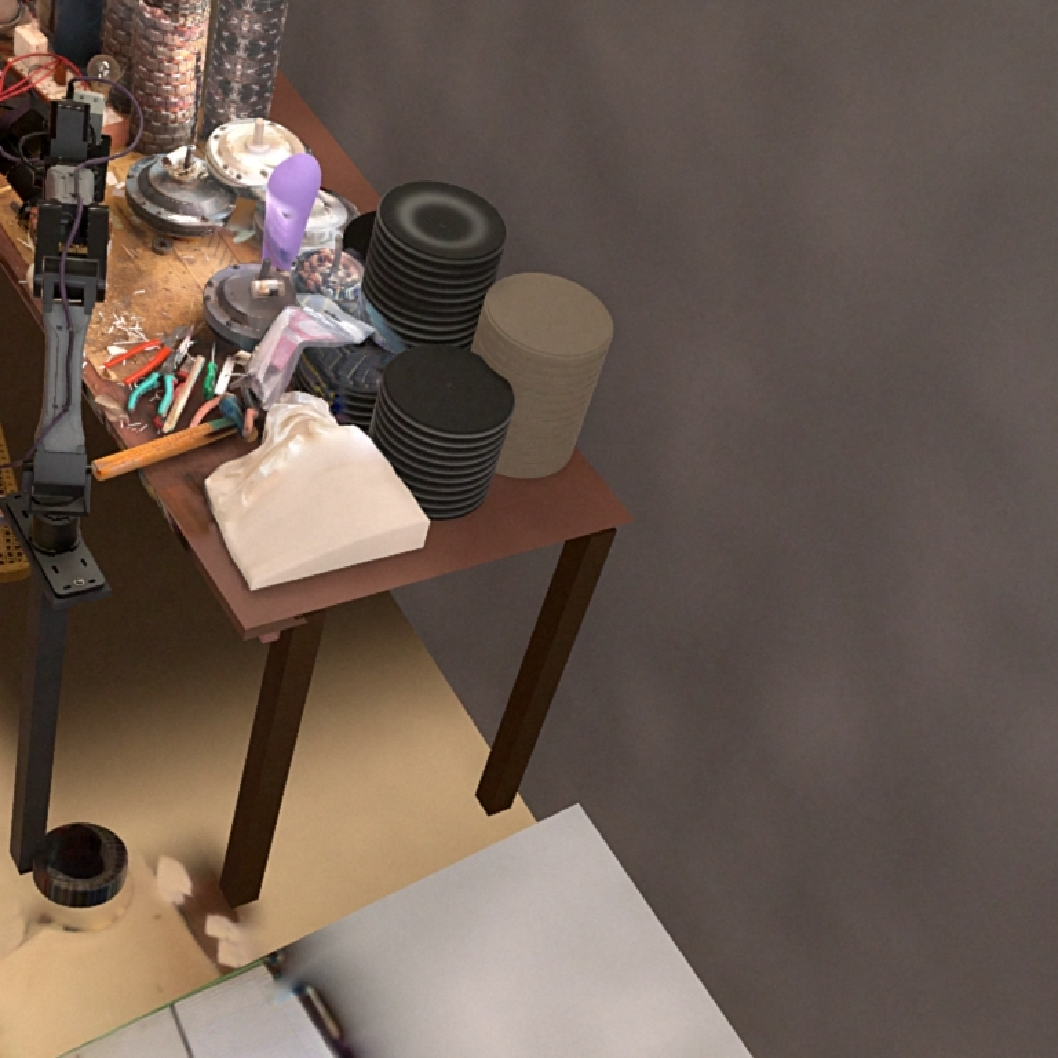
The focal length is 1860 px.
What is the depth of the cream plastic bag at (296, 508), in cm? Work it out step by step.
Actual span ≈ 27.0 cm
Endpoints: (230, 554), (380, 451)
Span in the image = √((380 - 230)² + (554 - 451)²) = 182 px
Distance = focal length · actual span / span in the image = 1860 · 27.0 / 182 = 275.9 cm
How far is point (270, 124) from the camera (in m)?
3.19
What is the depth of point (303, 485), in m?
2.66
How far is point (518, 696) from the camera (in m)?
3.18
